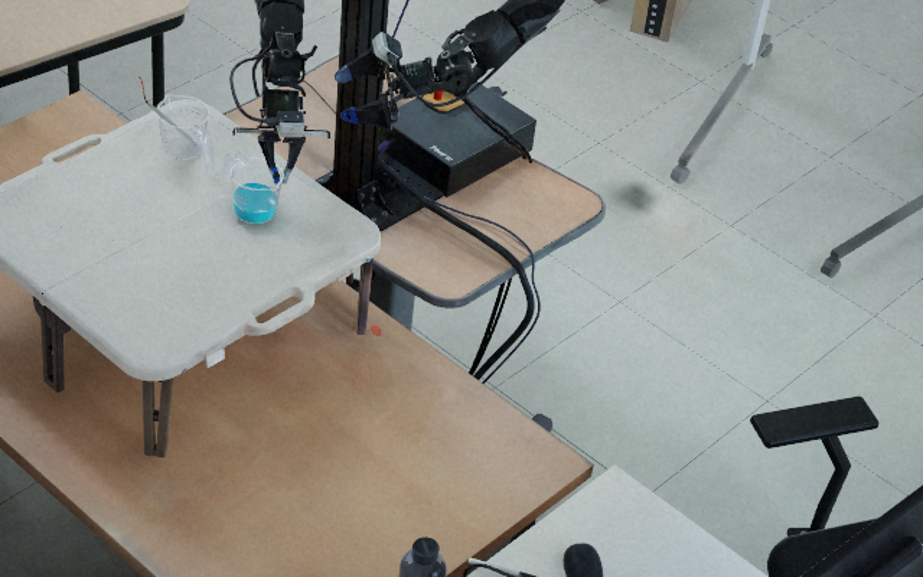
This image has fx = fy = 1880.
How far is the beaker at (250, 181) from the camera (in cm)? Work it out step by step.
Physical size ≈ 11.3 cm
Endpoints: (242, 220), (256, 157)
Apparent size = √((256 − 242)² + (220 − 157)²) = 65 px
Depth = focal length × physical size / apparent size = 1880 × 11.3 / 65 = 326.8 cm
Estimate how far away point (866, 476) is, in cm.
429.6
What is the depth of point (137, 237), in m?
3.212
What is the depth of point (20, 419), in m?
3.174
